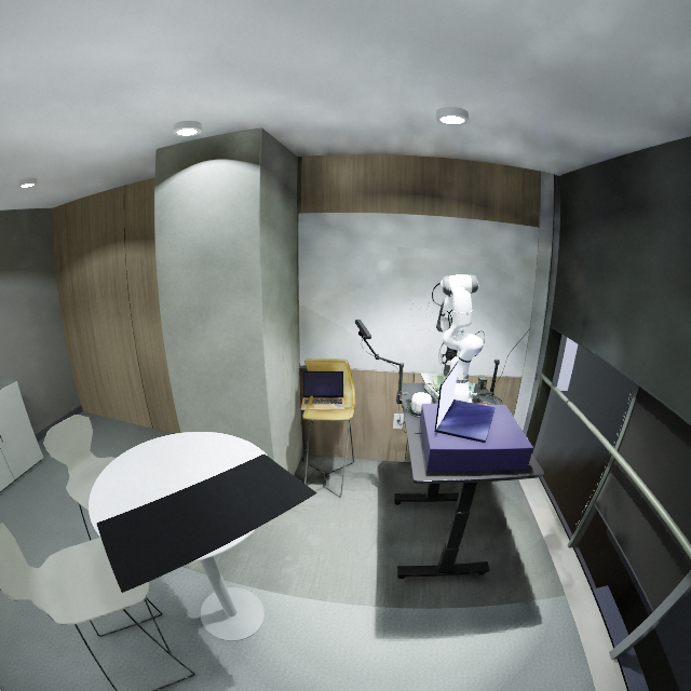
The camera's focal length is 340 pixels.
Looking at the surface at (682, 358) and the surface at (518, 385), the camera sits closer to the surface at (682, 358).
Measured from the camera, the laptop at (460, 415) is 1.6 m away.
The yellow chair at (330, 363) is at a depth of 2.6 m.
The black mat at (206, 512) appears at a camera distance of 1.0 m.
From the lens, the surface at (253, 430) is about 2.1 m away.
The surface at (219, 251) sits 1.8 m from the camera.
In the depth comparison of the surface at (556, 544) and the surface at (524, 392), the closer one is the surface at (556, 544).
